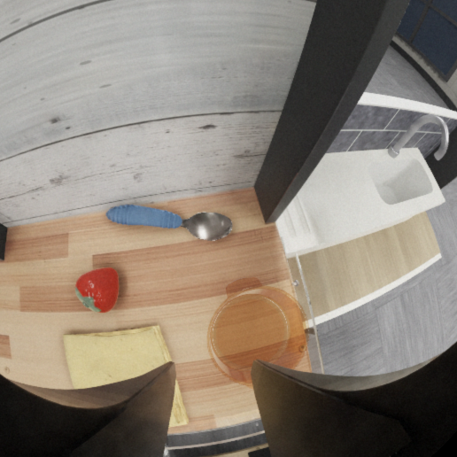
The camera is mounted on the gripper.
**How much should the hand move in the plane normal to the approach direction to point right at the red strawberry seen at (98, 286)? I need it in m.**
left 0.096 / down 0.017

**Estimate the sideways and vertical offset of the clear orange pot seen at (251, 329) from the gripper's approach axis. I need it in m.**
right 0.041 / down 0.066

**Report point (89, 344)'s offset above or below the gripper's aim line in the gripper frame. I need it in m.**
down 0.077

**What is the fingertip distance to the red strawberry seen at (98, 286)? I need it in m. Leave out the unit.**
0.134

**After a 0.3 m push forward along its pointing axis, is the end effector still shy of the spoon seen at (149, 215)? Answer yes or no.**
No.

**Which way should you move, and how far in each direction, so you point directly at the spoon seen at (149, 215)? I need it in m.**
left 0.059 / up 0.031

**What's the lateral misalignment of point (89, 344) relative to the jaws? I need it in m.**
left 0.115

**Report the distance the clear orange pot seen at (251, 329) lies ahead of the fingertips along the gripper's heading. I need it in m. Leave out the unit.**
0.096

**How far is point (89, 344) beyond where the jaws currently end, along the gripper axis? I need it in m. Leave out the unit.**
0.074

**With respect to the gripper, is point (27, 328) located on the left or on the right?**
left

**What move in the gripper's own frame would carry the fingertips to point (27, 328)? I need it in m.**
left 0.204 / down 0.084 / forward 0.080

